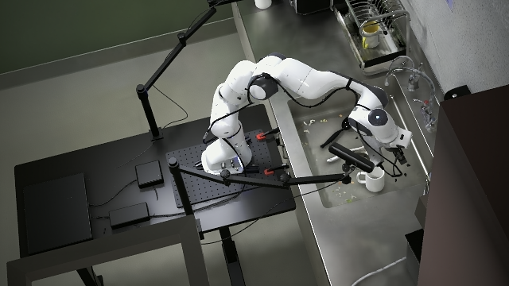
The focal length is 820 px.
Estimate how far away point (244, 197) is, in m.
3.55
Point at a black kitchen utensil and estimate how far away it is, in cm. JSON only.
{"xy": [346, 124], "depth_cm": 393.7}
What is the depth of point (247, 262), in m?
4.35
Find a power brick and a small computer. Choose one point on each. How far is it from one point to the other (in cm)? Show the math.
Power brick: pixel (125, 217), depth ≈ 351.1 cm
Small computer: pixel (153, 168), depth ≈ 365.0 cm
Offset in the image plane ≈ 23.3 cm
Depth offset = 365.0 − 351.1 = 13.9 cm
Distance = √(offset in the image plane² + depth offset²) = √(23.3² + 13.9²) = 27.1 cm
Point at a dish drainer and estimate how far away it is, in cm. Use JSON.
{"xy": [388, 37], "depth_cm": 396.3}
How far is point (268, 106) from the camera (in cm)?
434.5
